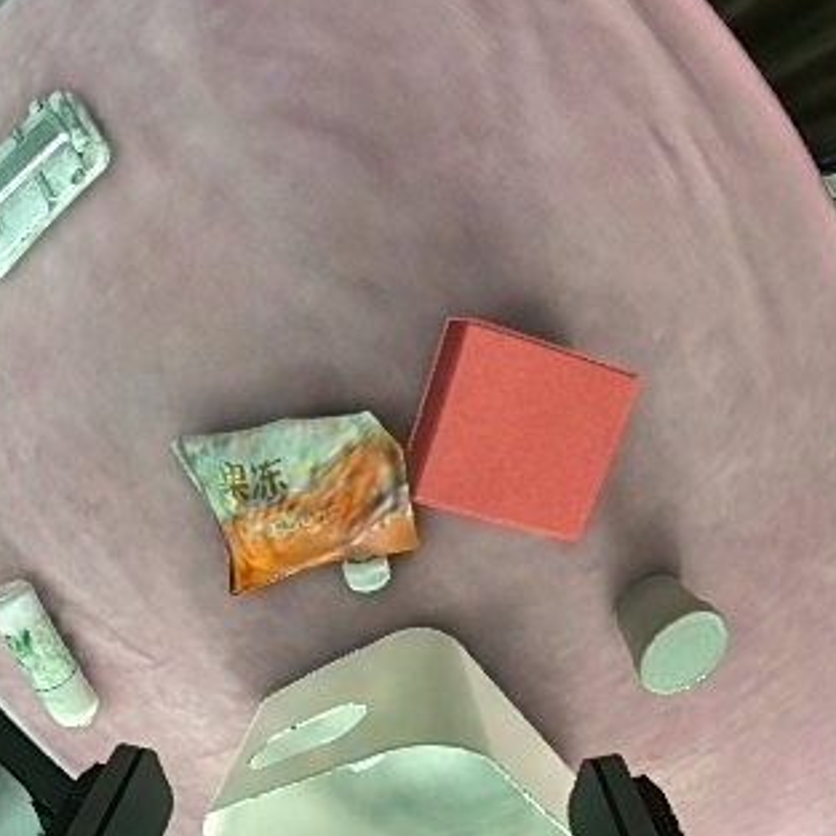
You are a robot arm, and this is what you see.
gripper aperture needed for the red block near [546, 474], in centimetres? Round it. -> A gripper closing on the red block near [546, 474] needs an opening of about 8 cm.
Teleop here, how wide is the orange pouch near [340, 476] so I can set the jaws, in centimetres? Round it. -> The orange pouch near [340, 476] has a width of 10 cm.
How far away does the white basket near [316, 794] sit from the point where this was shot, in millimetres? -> The z-distance from the camera to the white basket near [316, 794] is 280 mm.
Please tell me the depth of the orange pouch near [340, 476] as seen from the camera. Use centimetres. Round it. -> The range from the camera to the orange pouch near [340, 476] is 23 cm.
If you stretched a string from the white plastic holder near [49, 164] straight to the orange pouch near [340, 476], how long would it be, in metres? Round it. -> The distance from the white plastic holder near [49, 164] to the orange pouch near [340, 476] is 0.24 m.
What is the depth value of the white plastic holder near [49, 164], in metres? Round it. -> Relative to the camera, the white plastic holder near [49, 164] sits at a depth of 0.22 m.
